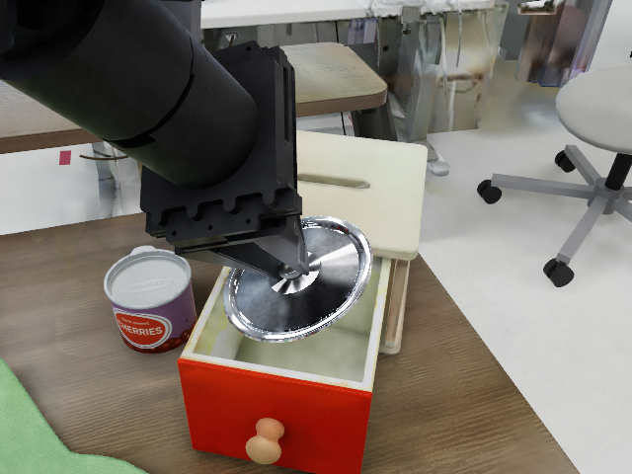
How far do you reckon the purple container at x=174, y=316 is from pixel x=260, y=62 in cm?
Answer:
23.5cm
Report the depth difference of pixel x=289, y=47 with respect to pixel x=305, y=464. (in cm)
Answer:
26.8cm
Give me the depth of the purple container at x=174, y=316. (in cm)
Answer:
44.8cm
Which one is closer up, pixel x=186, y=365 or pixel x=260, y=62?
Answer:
pixel x=260, y=62
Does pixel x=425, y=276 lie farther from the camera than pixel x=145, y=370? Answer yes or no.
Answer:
yes
